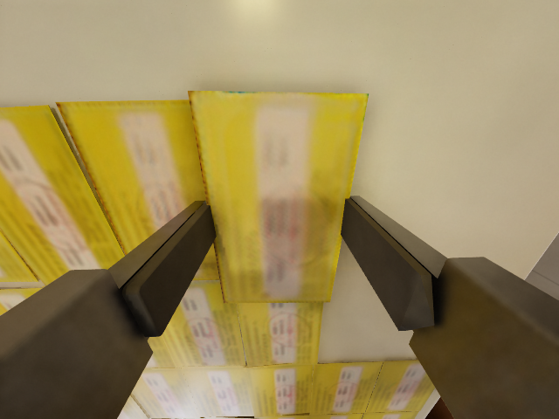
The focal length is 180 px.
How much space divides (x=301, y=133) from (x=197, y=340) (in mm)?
150

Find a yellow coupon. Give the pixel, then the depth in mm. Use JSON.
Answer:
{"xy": [331, 392], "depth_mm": 161}

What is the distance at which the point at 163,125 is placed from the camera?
0.071 meters

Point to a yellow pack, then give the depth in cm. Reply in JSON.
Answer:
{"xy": [251, 165], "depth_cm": 6.2}

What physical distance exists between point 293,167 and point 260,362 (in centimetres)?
15.6

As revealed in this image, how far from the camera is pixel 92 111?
0.069 metres

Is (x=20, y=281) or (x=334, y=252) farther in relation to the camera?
(x=20, y=281)

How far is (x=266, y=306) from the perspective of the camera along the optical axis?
114mm

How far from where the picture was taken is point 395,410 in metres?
0.178

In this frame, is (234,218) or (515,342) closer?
(515,342)

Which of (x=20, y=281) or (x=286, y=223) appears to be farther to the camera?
(x=20, y=281)

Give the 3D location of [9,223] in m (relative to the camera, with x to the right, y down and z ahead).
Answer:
(-0.131, 0.007, 0.087)

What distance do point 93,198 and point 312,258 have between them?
0.338 ft

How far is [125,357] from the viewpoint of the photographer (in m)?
0.033

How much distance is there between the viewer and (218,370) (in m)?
0.144

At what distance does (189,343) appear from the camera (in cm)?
12.9

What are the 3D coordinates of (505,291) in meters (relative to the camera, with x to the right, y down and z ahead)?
(0.030, 0.011, 0.024)

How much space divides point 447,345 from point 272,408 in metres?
0.222

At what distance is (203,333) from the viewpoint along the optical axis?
0.125m
